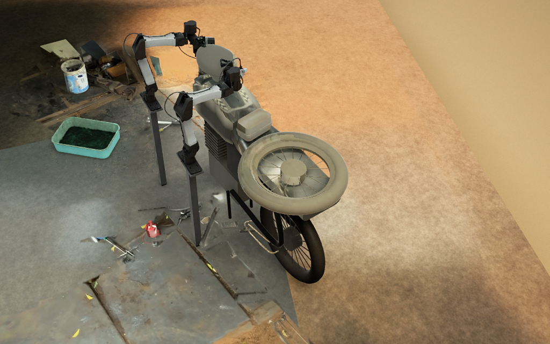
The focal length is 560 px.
the beige rounded box at x=256, y=123 real width - 0.14 m
length estimate for the teal tray - 0.47 m
the spoked wheel at x=315, y=146 width - 0.57 m
distance camera to the beige rounded box at x=256, y=123 - 3.07 m
nearer to lens (the spoked wheel at x=315, y=146 / the teal tray) - The spoked wheel
